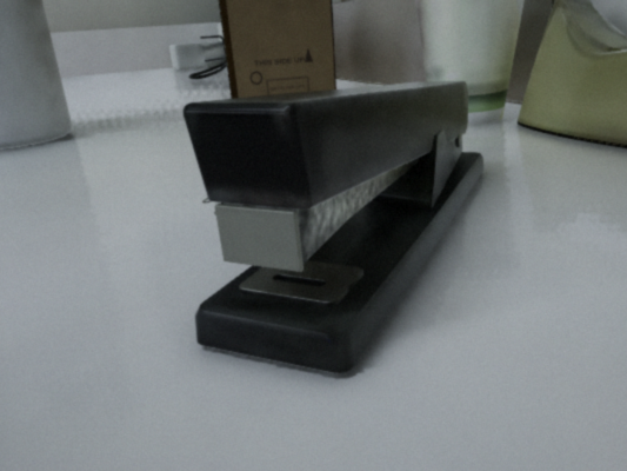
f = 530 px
Input: If I'm looking through this camera, how far away is the black stapler @ (x=369, y=160)? [cm] Leave out the unit.
Output: 13.1
Input: So how far is the spot at (x=561, y=12) from the black stapler @ (x=369, y=160)? [cm] Leave out the unit.
Output: 24.6
Input: Need to know how much deeper the spot at (x=562, y=156) is than the spot at (x=267, y=123). [cm] Leave out the unit.
Output: 16.7
Input: camera to the spot at (x=351, y=75) distance pls
[cm] Leave out the unit.
Output: 71.4
